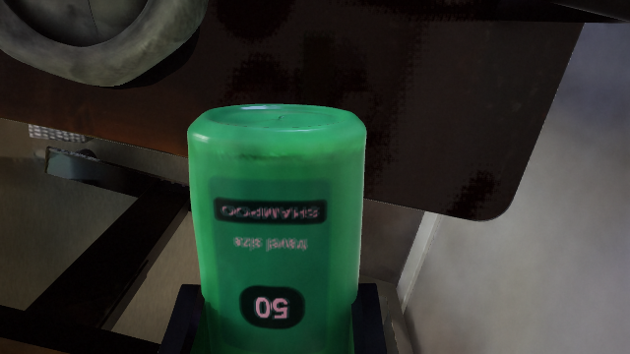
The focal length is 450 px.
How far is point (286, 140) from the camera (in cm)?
8.6
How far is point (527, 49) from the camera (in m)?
0.318
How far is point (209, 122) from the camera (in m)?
0.091
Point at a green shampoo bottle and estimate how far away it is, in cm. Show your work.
Position in the image: (281, 294)
Opposite edges: (194, 229), (361, 229)
Size in the image = 361 − 194 = 167 px
Actual size ≈ 3.8 cm
Depth = focal length × actual size / size in the image = 450 × 3.8 / 167 = 10.2 cm
